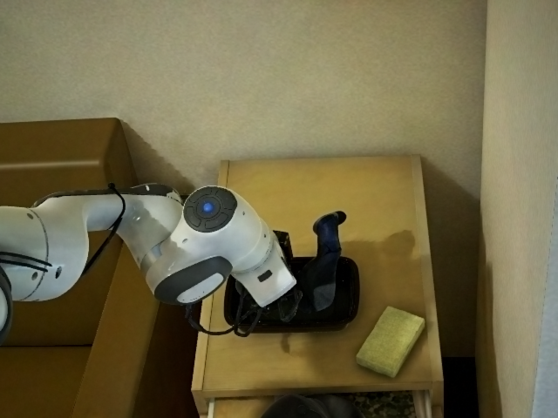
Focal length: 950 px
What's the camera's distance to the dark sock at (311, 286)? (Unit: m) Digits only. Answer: 1.53
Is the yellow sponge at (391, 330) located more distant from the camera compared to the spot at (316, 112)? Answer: No
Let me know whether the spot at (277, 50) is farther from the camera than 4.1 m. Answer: No
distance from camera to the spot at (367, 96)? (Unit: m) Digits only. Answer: 1.76
